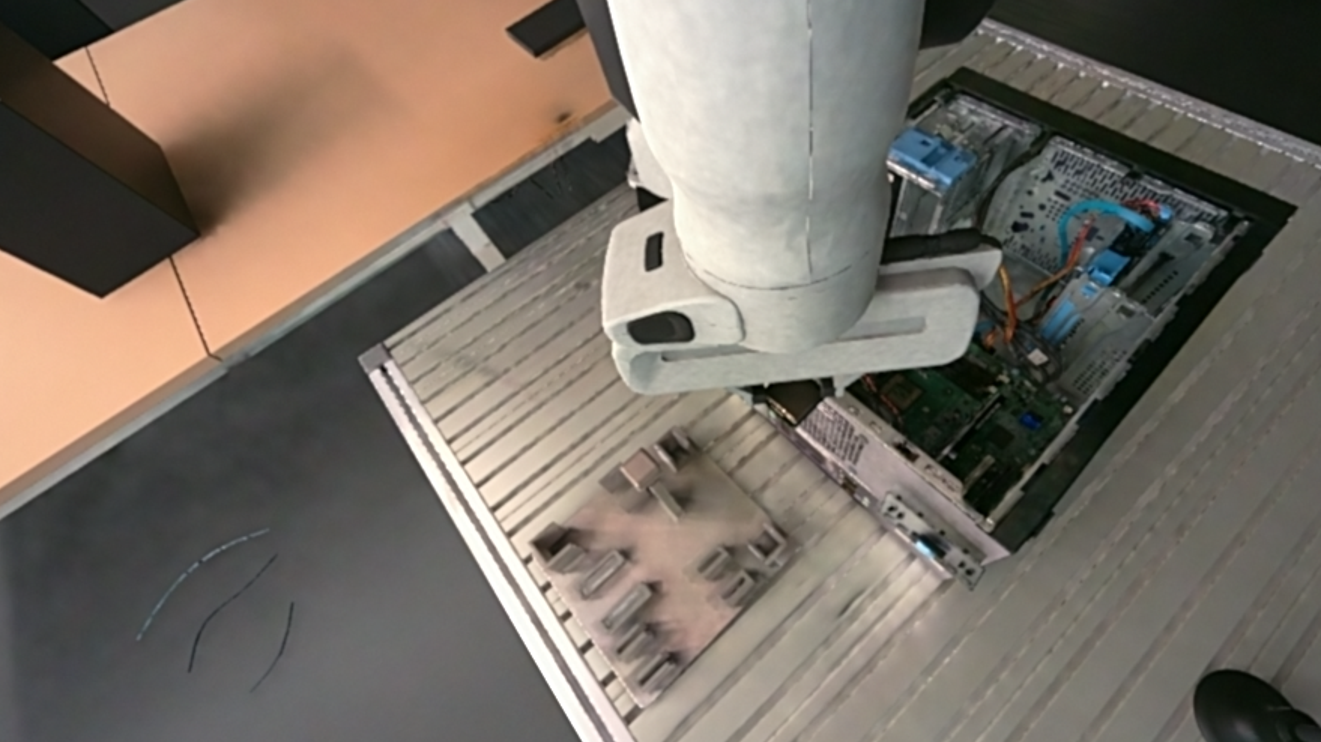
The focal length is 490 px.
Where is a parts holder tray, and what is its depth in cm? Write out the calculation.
Pixel: (666, 579)
Edges: (583, 629), (733, 479)
Size in the image = √((733 − 583)² + (629 − 479)²) = 212 px
Actual size ≈ 22.2 cm
Depth = focal length × actual size / size in the image = 490 × 22.2 / 212 = 51.3 cm
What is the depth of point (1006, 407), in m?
0.550
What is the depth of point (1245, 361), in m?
0.563
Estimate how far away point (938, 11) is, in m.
0.190
